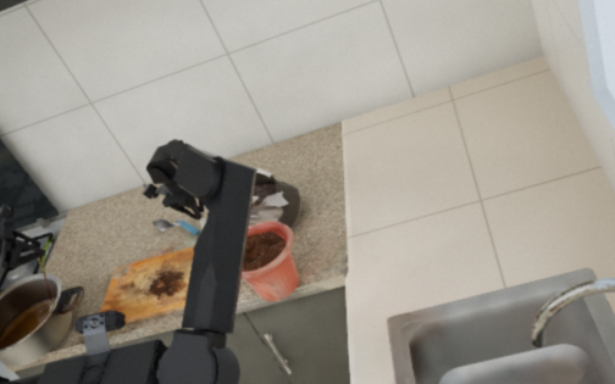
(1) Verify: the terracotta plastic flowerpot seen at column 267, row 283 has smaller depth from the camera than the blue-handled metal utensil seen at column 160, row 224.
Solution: yes
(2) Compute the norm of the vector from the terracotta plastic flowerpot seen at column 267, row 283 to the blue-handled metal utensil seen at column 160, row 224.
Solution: 0.57 m
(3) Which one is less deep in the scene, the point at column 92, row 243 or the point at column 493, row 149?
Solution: the point at column 493, row 149
